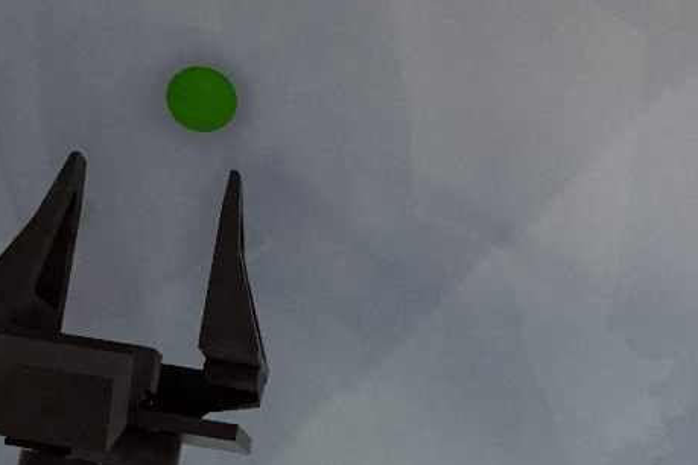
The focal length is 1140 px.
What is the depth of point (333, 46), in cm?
46.3
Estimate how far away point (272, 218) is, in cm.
51.2
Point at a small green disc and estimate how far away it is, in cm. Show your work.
Location: (190, 87)
Opposite edges: (165, 100), (237, 100)
Size in the image = 237 - 165 = 72 px
Actual size: about 3.0 cm
Depth = focal length * actual size / size in the image = 1140 * 3.0 / 72 = 47.5 cm
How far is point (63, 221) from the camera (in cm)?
44.8
